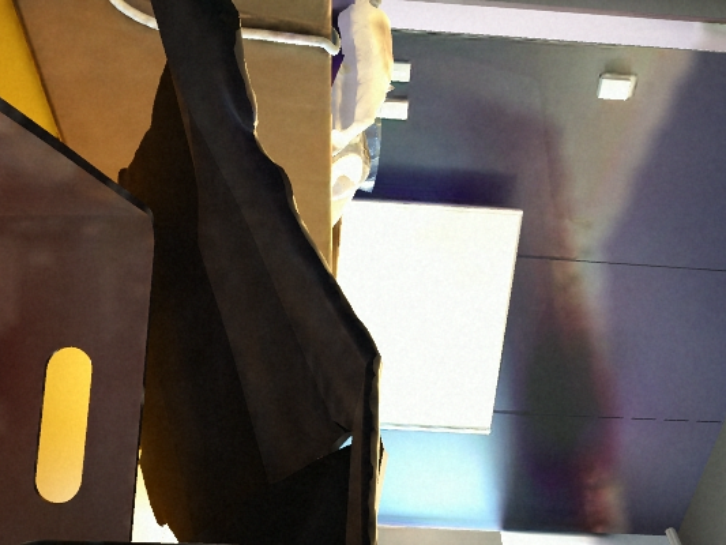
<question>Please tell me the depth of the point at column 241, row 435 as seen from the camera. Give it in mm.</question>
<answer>That's 382 mm.</answer>
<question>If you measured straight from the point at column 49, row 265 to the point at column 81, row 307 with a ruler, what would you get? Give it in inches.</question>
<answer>About 1.4 in, straight-line.</answer>
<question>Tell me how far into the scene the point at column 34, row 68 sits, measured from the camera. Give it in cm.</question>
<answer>It's roughly 63.0 cm from the lens.</answer>
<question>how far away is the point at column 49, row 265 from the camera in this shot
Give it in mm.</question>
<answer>Maybe 477 mm.</answer>
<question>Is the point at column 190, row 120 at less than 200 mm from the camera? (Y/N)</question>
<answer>N</answer>
